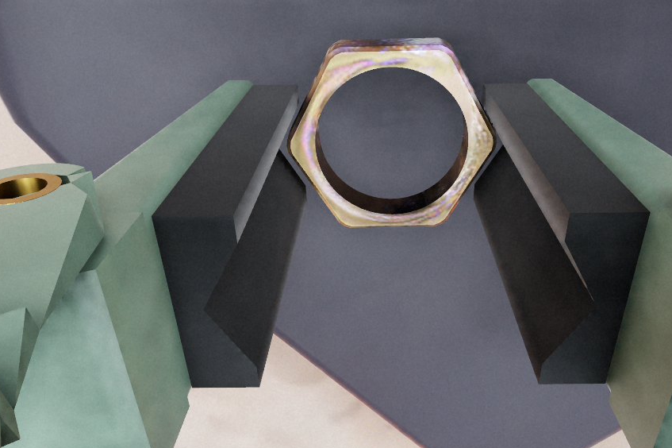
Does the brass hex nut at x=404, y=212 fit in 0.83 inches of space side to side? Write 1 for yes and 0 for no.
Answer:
0
